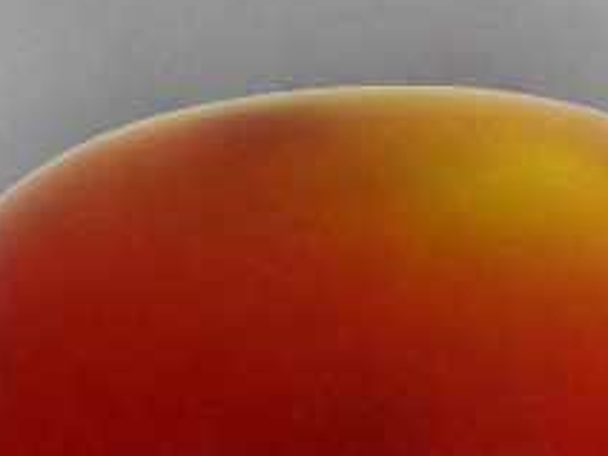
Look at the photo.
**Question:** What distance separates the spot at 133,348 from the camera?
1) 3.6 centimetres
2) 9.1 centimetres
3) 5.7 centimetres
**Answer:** 2)

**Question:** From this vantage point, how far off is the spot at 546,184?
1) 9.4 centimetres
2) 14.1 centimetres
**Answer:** 1)

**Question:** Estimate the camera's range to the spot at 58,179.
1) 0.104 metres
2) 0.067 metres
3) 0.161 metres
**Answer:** 1)

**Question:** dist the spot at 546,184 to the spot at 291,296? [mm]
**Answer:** 18 millimetres

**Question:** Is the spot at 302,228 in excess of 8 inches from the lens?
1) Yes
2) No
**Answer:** 2)

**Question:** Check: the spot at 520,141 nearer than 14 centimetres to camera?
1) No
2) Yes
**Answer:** 2)

